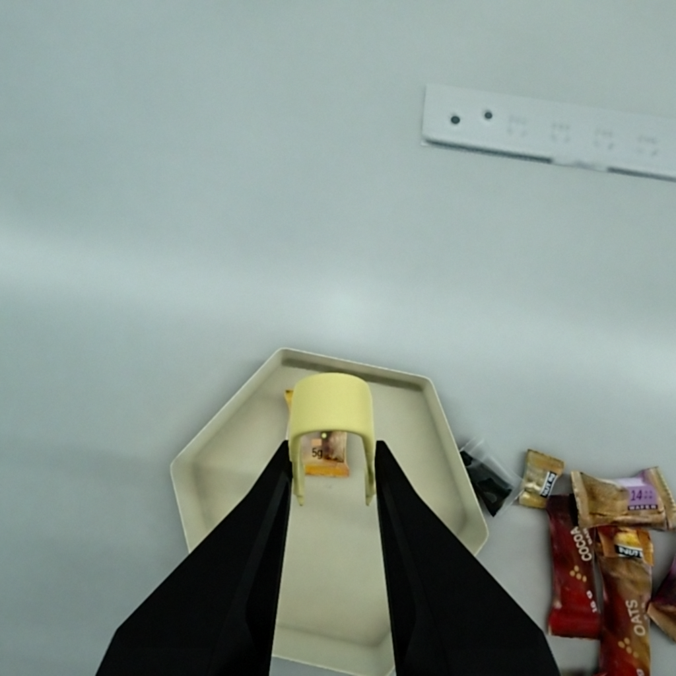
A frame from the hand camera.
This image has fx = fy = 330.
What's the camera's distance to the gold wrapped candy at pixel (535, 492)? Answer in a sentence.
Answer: Looking through the camera, the gold wrapped candy at pixel (535, 492) is about 258mm away.
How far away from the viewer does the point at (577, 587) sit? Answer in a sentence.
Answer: Measured from the camera, the point at (577, 587) is 242mm away.
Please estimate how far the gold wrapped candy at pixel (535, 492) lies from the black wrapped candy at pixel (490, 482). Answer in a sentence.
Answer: The distance separating the gold wrapped candy at pixel (535, 492) and the black wrapped candy at pixel (490, 482) is roughly 38mm.
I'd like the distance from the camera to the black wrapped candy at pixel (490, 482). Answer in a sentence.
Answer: As far as I can tell, the black wrapped candy at pixel (490, 482) is 255mm from the camera.
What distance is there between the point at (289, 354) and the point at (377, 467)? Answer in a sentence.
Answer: The point at (289, 354) and the point at (377, 467) sit about 160mm from each other.
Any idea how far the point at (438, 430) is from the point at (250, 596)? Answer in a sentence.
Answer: The estimated distance from the point at (250, 596) to the point at (438, 430) is 196mm.
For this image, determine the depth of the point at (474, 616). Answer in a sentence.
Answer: Relative to the camera, the point at (474, 616) sits at a depth of 62mm.
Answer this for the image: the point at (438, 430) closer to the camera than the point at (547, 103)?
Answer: yes
